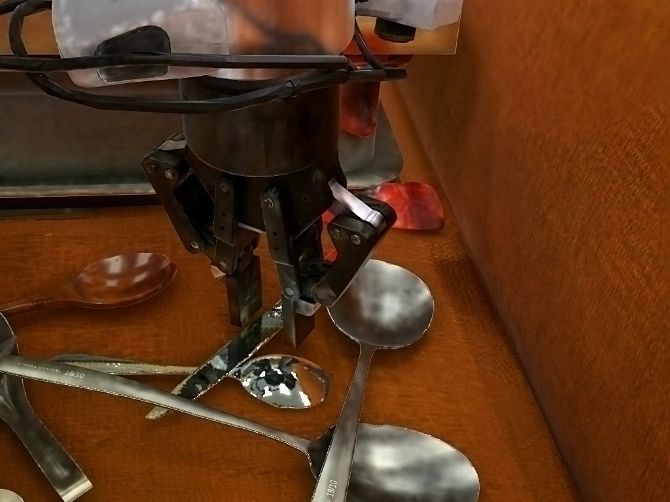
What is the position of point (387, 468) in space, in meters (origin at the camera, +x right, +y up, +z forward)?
(0.025, -0.104, 0.569)

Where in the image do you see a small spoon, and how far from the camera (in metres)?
(274, 387), 0.606 metres

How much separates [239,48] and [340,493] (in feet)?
0.66

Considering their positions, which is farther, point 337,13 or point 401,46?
point 401,46

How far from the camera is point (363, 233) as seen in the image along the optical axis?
55.9cm

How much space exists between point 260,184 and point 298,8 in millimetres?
115

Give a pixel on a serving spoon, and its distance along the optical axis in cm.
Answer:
[367,310], 67.7 cm

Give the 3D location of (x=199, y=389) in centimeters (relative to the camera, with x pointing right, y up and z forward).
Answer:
(-6.8, -7.0, 60.0)

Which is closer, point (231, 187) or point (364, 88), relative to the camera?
point (231, 187)

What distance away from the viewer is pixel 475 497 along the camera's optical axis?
0.55 metres

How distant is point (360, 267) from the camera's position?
0.58m

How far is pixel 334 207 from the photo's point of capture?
1.871 feet

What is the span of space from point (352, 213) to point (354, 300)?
121 millimetres

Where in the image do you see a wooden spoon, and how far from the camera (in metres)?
[94, 289], 0.671 metres

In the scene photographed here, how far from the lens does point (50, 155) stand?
73.3 cm

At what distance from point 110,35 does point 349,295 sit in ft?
0.81

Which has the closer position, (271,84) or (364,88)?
(271,84)

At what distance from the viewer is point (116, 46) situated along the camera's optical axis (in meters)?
0.49

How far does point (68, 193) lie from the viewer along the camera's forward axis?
73.2 centimetres

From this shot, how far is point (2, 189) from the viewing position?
0.73 m
